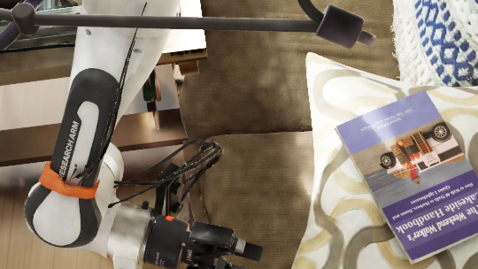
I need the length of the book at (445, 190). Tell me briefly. Based on the photo, the length of the book at (445, 190) is estimated at 23.5cm.
